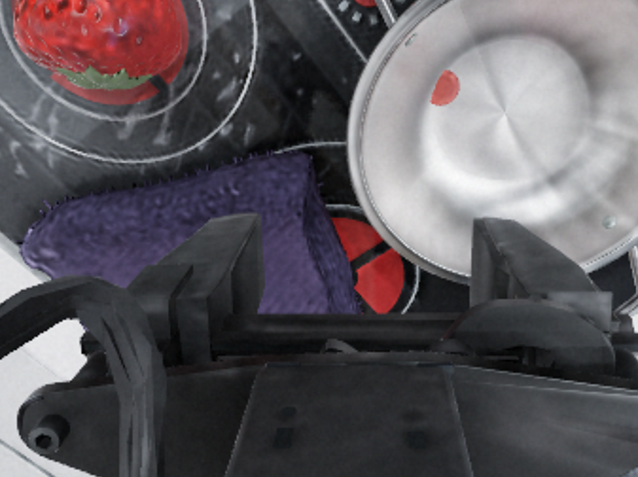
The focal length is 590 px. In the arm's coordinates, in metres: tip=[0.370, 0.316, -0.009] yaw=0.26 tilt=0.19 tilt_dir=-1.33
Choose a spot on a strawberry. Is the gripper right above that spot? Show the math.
Strawberry: pixel (88, 8)
Spot straight below the gripper: (365, 211)
Offset right in the picture ~ -0.065 m
Offset up in the picture ~ 0.060 m
Picture right, in the arm's axes = (cos(yaw), sin(yaw)) = (cos(0.26), sin(0.26)) = (0.966, 0.257)
Picture up, in the arm's axes = (-sin(yaw), cos(yaw)) = (-0.257, 0.966)
Move = offset right * picture right + offset up * picture up = -0.065 * (0.966, 0.257) + 0.060 * (-0.257, 0.966) = (-0.078, 0.041) m
Goal = tip + move = (0.370, 0.316) + (-0.078, 0.041) = (0.292, 0.357) m
Length of the move = sqrt((-0.078)**2 + 0.041**2) = 0.088 m
Lined up (within 0.02 m)? 0.088 >= 0.02, so no
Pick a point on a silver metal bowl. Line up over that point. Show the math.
Silver metal bowl: pixel (606, 148)
Spot straight below the gripper: (365, 211)
Offset right in the picture ~ 0.077 m
Offset up in the picture ~ 0.012 m
Picture right, in the arm's axes = (cos(yaw), sin(yaw)) = (cos(0.26), sin(0.26)) = (0.966, 0.257)
Picture up, in the arm's axes = (-sin(yaw), cos(yaw)) = (-0.257, 0.966)
Move = offset right * picture right + offset up * picture up = 0.077 * (0.966, 0.257) + 0.012 * (-0.257, 0.966) = (0.071, 0.031) m
Goal = tip + move = (0.370, 0.316) + (0.071, 0.031) = (0.441, 0.347) m
Length of the move = sqrt(0.071**2 + 0.031**2) = 0.077 m
Lined up already (within 0.02 m)? 0.077 >= 0.02, so no
